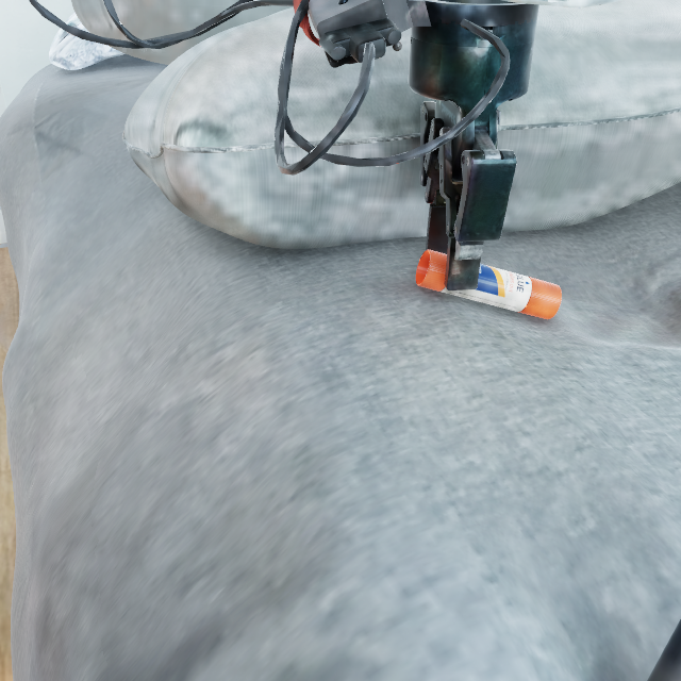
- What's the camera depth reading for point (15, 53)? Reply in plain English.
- It's 1774mm away.
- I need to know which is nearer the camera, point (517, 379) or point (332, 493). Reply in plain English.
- Point (332, 493) is closest.
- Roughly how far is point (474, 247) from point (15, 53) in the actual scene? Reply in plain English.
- Roughly 1649mm.
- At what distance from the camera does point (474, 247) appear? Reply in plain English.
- Looks like 488mm.
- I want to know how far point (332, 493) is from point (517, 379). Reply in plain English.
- My estimate is 141mm.
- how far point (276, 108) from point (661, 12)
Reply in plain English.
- Roughly 382mm.
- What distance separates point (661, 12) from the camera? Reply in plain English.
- It's 675mm away.
